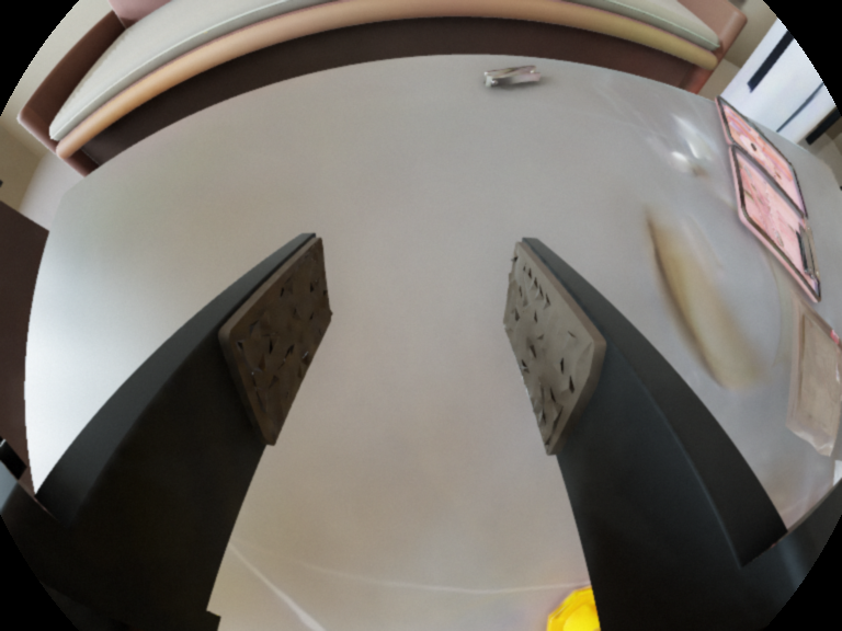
Measured in the wrist cam image, the small silver nail clipper near column 510, row 75's vertical distance from the end effector's aim line is 9.2cm up.
In the wrist camera frame, the gripper points at the pink manicure case near column 735, row 144 by going up.
The end effector reaches the surface at column 433, row 119 with its fingertips after moving 0.6cm right, 5.2cm up and 13.2cm forward.
For the tool tip to get to the surface at column 447, row 87, move it 1.6cm right, 7.9cm up and 15.8cm forward.
Aligning the claw with the surface at column 165, row 316 in the gripper's own frame takes 14.8cm left and 3.9cm down.
The left-right offset of the small silver nail clipper near column 510, row 75 with respect to the end effector is 6.0cm right.
From the hand's current position, the pink manicure case near column 735, row 144 is to the right.
